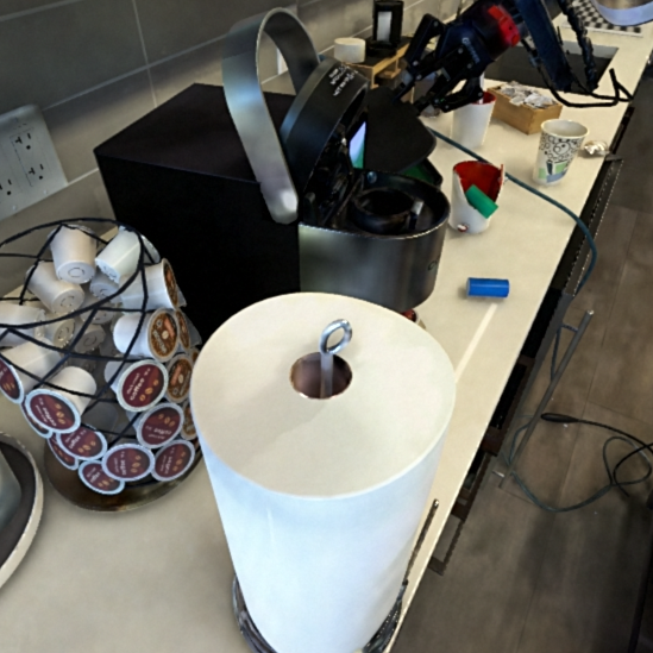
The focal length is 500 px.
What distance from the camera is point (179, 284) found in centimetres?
56.0

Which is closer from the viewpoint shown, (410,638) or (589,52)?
(589,52)

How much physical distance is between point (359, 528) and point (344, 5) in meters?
1.17

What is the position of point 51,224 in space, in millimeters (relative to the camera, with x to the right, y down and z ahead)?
(-277, -103, 484)

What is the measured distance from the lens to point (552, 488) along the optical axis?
5.002 feet

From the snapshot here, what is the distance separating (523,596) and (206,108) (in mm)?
1359

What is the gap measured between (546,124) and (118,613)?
110.2cm

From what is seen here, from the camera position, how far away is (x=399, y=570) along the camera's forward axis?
1.244ft

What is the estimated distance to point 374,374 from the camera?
0.28 meters

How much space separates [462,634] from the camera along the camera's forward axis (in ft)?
4.11

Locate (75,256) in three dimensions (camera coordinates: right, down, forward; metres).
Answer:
(-0.250, -0.071, 0.482)

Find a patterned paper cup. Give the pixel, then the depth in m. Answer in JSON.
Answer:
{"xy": [548, 169], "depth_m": 1.040}

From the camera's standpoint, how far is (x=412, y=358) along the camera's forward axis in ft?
0.95

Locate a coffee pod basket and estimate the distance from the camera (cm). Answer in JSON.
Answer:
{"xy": [81, 277], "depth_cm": 50.1}

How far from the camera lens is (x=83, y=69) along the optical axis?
0.62m

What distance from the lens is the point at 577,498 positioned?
1.50m

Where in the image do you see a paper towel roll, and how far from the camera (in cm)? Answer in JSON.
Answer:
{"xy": [327, 581], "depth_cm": 29.7}

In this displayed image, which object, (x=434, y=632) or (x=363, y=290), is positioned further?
(x=434, y=632)

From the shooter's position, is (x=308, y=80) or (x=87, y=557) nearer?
(x=308, y=80)

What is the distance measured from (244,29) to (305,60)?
9.4cm
